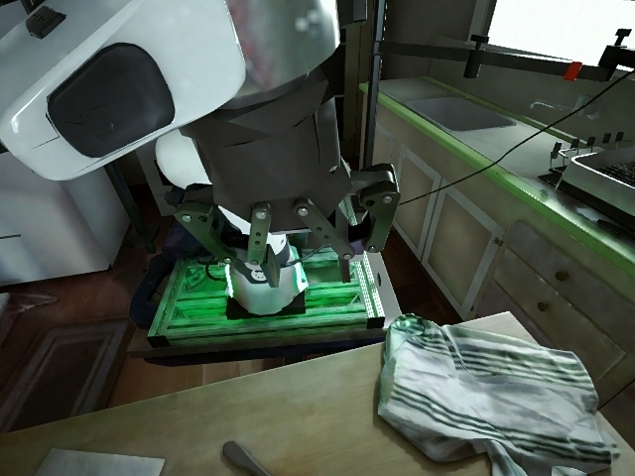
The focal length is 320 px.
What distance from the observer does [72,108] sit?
0.080 metres

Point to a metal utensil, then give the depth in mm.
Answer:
(229, 449), 460 mm

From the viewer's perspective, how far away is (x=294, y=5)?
95 millimetres

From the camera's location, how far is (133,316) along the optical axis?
2.331ft

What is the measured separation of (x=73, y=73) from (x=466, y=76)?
77.1 centimetres

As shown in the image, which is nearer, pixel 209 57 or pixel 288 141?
pixel 209 57

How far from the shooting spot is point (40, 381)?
1507 millimetres

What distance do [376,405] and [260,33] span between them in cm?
54.0

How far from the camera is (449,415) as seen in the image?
485 millimetres

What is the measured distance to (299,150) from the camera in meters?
0.139

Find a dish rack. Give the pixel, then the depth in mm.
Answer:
[587, 177], 915 mm

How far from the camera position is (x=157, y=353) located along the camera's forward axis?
0.688 meters

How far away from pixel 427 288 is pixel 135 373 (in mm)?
1632

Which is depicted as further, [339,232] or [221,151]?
[339,232]

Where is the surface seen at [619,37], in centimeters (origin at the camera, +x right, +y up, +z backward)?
(49.9, 33.2, -52.1)

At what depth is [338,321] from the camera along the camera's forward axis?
678mm

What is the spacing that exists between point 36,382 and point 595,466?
2063 mm

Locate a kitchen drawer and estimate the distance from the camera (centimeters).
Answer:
(549, 260), 100.4 centimeters

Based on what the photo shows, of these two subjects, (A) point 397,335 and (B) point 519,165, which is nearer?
(A) point 397,335

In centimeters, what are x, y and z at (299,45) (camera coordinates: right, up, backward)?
(-0.6, 6.3, -10.3)

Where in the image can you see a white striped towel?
(495, 410)
